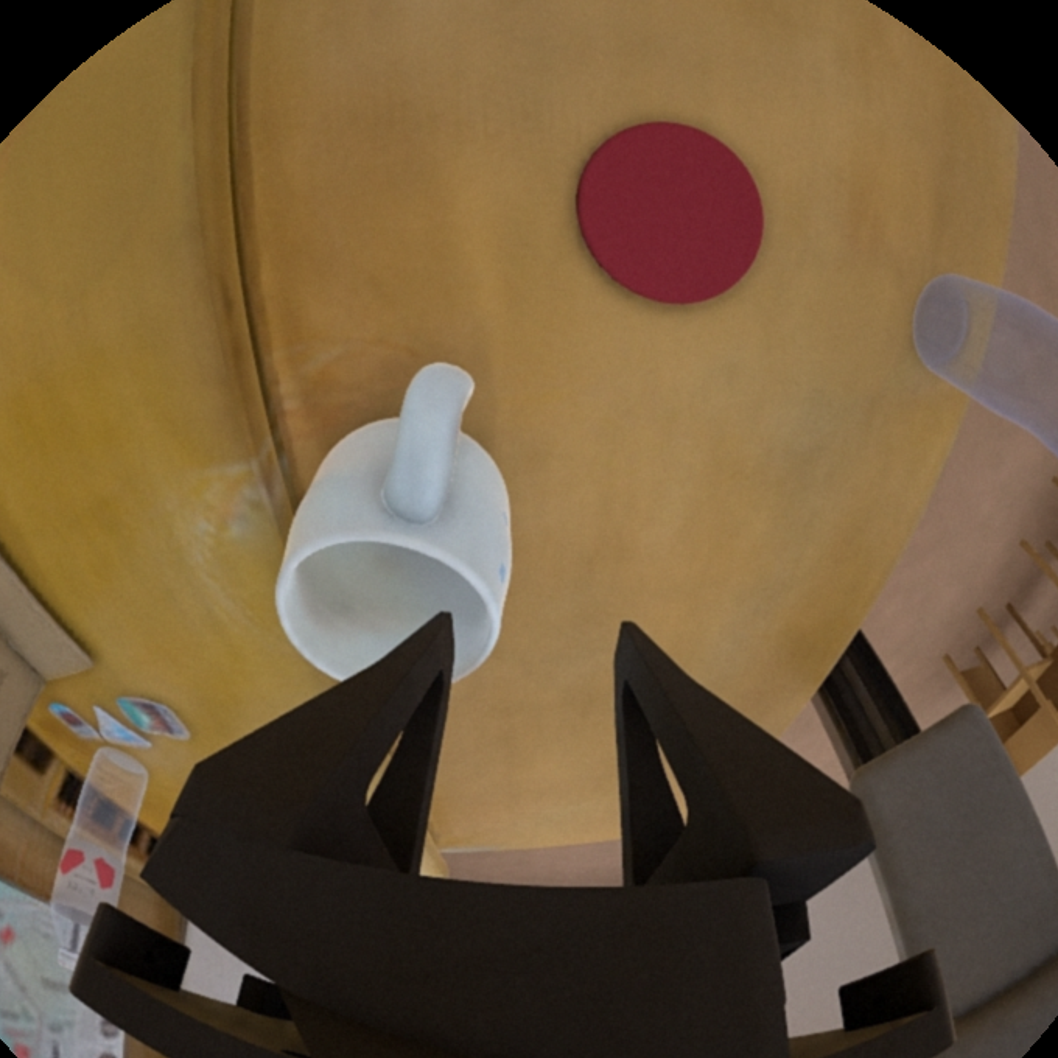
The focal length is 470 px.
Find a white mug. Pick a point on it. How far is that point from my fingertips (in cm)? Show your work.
Where the fingertips would meet: at (535, 635), depth: about 11.9 cm
White mug: at (397, 501), depth: about 13.9 cm
Forward = object depth - fingertip depth = 13.9 - 11.9 = 2.0 cm
Right of the fingertips: about -4.1 cm
Down from the fingertips: about -3.9 cm
Distance = sqrt(forward^2 + right^2 + down^2) = sqrt(2.0^2 + (-4.1)^2 + (-3.9)^2) = 6.0 cm
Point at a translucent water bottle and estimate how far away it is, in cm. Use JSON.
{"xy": [991, 357], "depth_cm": 12.8}
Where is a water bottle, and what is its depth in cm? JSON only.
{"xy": [89, 881], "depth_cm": 23.0}
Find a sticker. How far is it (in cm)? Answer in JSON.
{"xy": [136, 708], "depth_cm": 27.7}
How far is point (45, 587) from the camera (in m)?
0.19
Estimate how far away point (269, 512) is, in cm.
18.5
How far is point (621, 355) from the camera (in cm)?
20.2
